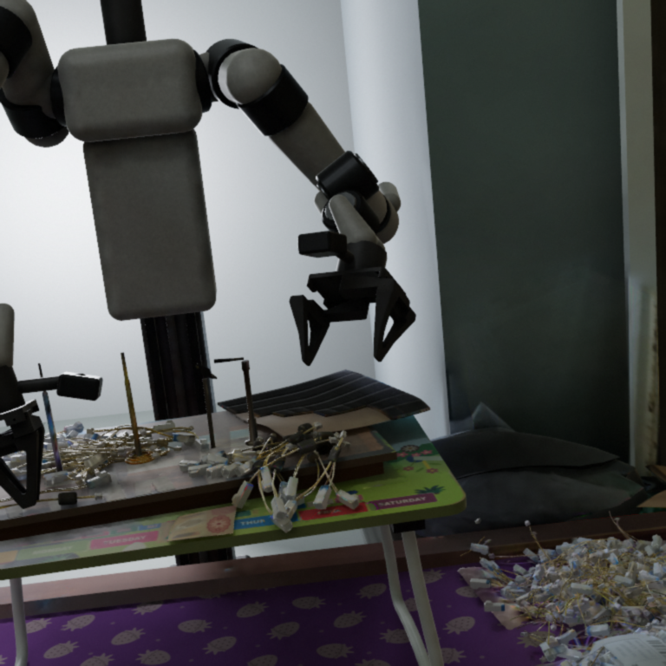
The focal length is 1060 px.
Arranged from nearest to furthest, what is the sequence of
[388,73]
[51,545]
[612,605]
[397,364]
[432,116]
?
[51,545], [612,605], [432,116], [388,73], [397,364]

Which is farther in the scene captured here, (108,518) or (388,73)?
(388,73)

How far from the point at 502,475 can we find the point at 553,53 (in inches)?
27.18

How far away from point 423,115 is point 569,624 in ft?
2.851

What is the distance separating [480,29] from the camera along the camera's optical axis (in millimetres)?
1713

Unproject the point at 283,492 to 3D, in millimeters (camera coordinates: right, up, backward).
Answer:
(-52, -167, -1108)

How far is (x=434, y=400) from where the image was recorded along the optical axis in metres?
2.082

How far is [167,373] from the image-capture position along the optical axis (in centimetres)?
180.2

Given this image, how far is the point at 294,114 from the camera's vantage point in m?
1.504

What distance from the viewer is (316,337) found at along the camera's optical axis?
124.9cm

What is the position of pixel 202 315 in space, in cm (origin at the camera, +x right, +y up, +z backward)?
(-22.6, 3.1, -183.5)

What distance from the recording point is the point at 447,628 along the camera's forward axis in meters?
1.364

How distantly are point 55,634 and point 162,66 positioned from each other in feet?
2.666

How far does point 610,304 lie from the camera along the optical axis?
6.042 ft

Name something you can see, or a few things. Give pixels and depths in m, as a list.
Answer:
- flat sheet (367,412): 1.306 m
- beige banknote (184,529): 1.089 m

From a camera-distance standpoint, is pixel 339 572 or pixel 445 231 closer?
pixel 339 572

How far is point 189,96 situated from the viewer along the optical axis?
1541 millimetres

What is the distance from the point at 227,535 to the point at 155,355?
746mm
